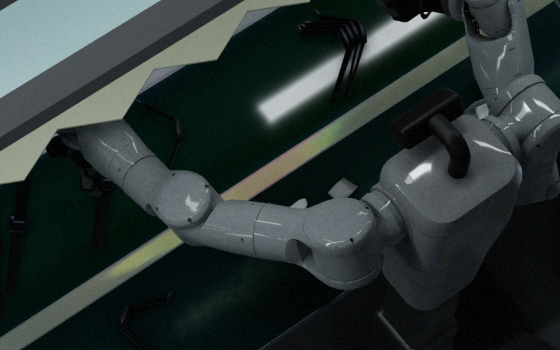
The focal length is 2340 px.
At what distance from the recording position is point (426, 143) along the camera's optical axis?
3843mm

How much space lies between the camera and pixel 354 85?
448.1 cm

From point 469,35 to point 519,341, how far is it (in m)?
0.993

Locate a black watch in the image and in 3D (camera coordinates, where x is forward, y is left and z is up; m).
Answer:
(20, 216), at (4.315, 0.480, -0.077)

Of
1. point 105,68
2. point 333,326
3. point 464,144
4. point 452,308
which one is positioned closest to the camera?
point 105,68

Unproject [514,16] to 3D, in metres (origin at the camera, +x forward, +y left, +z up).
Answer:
(4.188, -0.420, 0.283)

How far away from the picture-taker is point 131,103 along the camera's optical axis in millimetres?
3786

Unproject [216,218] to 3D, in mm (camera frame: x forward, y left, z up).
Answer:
(3893, 107, -73)

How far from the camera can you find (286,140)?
4422 millimetres

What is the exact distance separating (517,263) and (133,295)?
3.860 feet

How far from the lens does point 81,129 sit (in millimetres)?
4032

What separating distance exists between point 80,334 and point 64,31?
64.9 cm

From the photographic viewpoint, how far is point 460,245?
387.9cm

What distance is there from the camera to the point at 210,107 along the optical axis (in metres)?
4.448

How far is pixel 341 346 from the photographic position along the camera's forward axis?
5.030 m

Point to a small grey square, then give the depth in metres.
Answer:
(337, 191), 4.365 metres

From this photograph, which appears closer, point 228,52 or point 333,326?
point 228,52

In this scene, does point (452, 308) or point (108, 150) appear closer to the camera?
point (108, 150)

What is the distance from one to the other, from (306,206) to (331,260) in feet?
1.839
